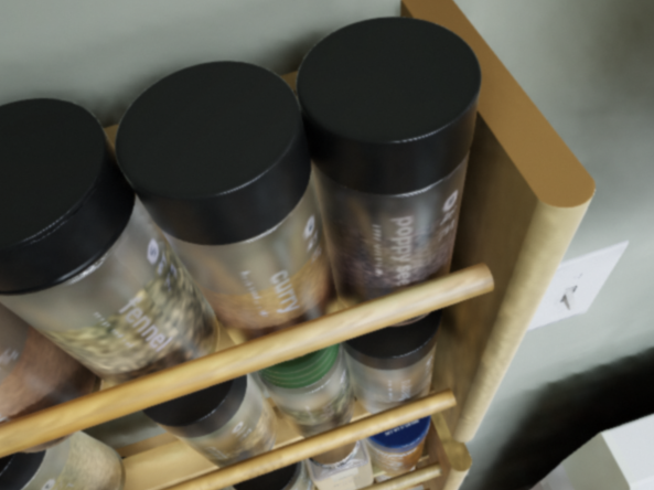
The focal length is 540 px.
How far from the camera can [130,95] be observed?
179 mm

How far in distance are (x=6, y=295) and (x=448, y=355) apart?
0.658ft

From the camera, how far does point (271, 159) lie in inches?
4.95

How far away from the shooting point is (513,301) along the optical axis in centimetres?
17.2

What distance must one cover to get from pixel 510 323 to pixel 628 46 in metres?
0.137

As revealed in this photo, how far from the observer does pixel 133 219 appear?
0.484 feet

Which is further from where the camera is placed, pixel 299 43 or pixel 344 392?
pixel 344 392

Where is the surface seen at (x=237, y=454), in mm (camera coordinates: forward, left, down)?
(285, 47, 109)

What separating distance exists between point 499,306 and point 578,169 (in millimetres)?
60

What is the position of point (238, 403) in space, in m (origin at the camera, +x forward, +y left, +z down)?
(0.248, 0.040, 0.072)

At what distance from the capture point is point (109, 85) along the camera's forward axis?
0.570 ft

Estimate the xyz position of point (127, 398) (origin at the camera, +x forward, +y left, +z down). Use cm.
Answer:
(17.0, 6.2, 4.8)

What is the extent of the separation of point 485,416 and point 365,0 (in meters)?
0.641

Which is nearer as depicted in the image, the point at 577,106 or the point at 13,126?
the point at 13,126

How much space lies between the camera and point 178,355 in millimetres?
189

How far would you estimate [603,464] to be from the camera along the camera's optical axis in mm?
553

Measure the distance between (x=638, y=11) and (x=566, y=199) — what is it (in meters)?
0.136

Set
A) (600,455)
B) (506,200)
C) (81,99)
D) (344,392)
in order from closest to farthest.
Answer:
1. (506,200)
2. (81,99)
3. (344,392)
4. (600,455)

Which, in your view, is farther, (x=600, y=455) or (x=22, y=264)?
(x=600, y=455)

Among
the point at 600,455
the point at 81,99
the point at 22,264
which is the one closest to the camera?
the point at 22,264

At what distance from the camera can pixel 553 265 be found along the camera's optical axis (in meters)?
0.153

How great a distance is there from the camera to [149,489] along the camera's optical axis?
1.047 feet

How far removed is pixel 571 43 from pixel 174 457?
11.90 inches
